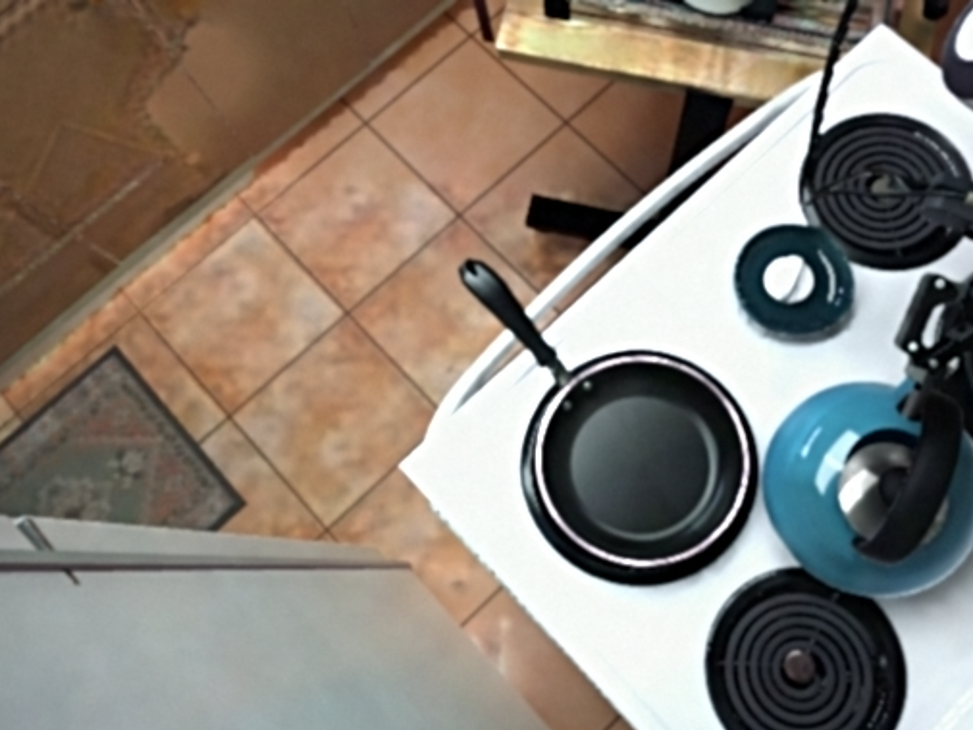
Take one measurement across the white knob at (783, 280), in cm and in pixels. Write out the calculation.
True size ≈ 5.2 cm
Opposite edges: (765, 285), (812, 275)
Apparent size = sqrt((812 - 765)^2 + (285 - 275)^2) = 48 px
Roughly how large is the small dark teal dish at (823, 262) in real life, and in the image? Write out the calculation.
True size ≈ 12.9 cm
Opposite edges: (732, 279), (855, 279)
Apparent size = 855 - 732 = 123 px
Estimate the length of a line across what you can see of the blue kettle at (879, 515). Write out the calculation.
True size ≈ 20.0 cm
Opposite edges: (849, 381), (897, 594)
Apparent size = sqrt((897 - 849)^2 + (594 - 381)^2) = 218 px
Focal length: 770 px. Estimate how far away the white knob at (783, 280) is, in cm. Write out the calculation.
Depth = focal length * true size / apparent size = 770 * 5.2 / 48 = 83.4 cm
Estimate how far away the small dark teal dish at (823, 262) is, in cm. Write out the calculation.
Depth = focal length * true size / apparent size = 770 * 12.9 / 123 = 80.8 cm
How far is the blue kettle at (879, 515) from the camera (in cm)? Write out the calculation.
Depth = focal length * true size / apparent size = 770 * 20.0 / 218 = 70.6 cm
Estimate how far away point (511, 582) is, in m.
0.78
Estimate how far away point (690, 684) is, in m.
0.75
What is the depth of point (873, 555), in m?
0.64
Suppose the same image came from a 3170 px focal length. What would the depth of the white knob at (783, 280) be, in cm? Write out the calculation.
Depth = focal length * true size / apparent size = 3170 * 5.2 / 48 = 343.4 cm
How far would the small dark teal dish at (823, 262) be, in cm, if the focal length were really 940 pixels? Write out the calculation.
Depth = focal length * true size / apparent size = 940 * 12.9 / 123 = 98.6 cm
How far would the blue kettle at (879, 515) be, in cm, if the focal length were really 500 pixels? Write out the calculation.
Depth = focal length * true size / apparent size = 500 * 20.0 / 218 = 45.9 cm
